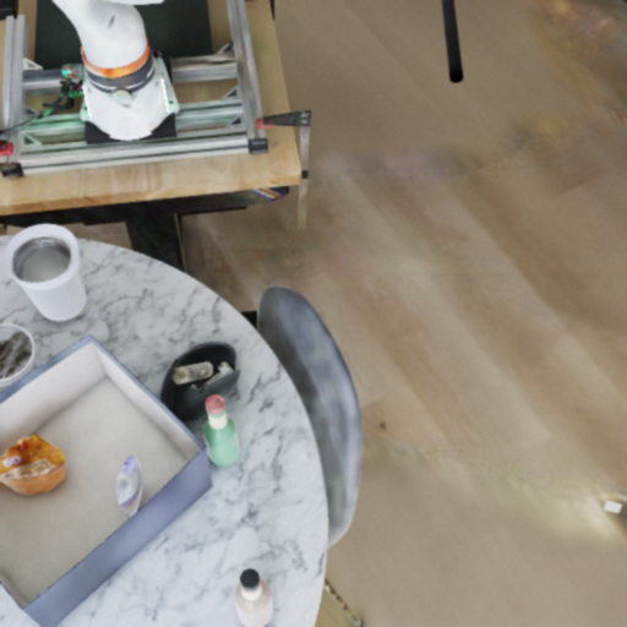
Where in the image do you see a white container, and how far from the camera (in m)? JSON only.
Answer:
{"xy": [58, 299], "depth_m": 1.387}

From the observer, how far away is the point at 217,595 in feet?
4.005

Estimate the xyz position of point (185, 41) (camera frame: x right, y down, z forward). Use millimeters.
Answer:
(-271, -577, 1842)

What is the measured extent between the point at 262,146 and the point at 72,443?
68.2cm

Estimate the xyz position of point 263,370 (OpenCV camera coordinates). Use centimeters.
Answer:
(-8.0, 9.2, 141.1)

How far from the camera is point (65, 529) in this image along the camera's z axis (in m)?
1.265

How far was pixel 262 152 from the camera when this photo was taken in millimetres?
1696

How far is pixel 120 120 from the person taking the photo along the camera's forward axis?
1606mm

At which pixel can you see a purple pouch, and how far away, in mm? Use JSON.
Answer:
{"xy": [134, 473], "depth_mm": 1189}

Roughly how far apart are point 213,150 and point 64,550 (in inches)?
31.55

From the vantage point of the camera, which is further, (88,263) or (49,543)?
(88,263)

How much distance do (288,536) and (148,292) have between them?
49.0 centimetres

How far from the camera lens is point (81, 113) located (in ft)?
5.436

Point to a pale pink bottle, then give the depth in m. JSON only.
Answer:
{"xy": [257, 601], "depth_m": 1.107}

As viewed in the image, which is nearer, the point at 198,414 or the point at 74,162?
the point at 198,414

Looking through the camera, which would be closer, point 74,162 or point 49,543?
point 49,543

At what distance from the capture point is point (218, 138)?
1.663 m

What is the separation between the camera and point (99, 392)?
1.383m

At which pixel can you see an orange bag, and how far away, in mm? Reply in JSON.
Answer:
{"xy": [34, 459], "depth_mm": 1251}

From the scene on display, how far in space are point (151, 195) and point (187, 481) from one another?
25.51 inches

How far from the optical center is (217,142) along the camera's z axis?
1.660 meters

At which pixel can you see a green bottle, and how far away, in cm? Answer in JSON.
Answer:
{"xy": [222, 428], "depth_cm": 122.9}
